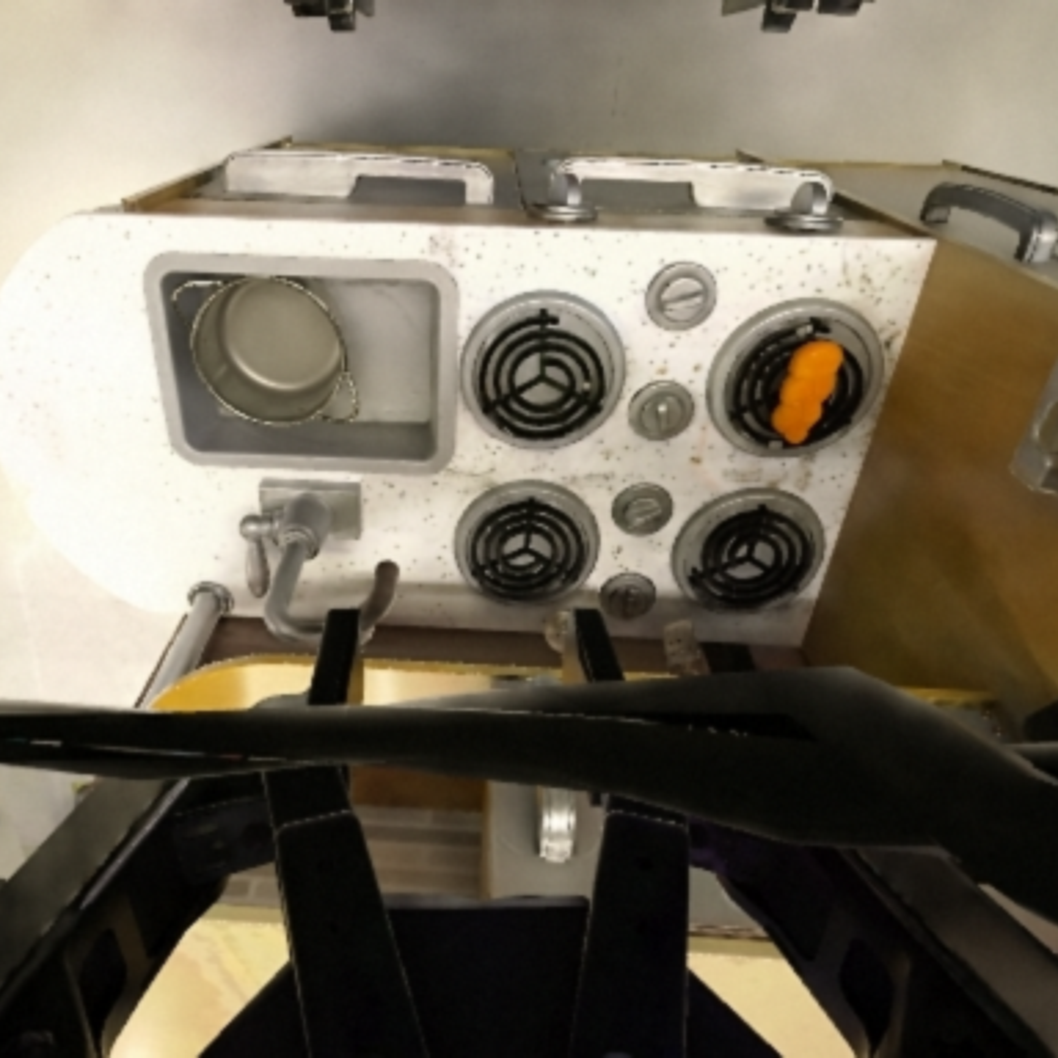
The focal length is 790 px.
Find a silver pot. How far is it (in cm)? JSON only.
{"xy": [254, 340], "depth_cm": 72.5}
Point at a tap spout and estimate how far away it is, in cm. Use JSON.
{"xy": [290, 629], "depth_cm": 56.9}
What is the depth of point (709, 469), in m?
0.692
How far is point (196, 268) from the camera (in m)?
0.628
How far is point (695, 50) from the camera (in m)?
1.012
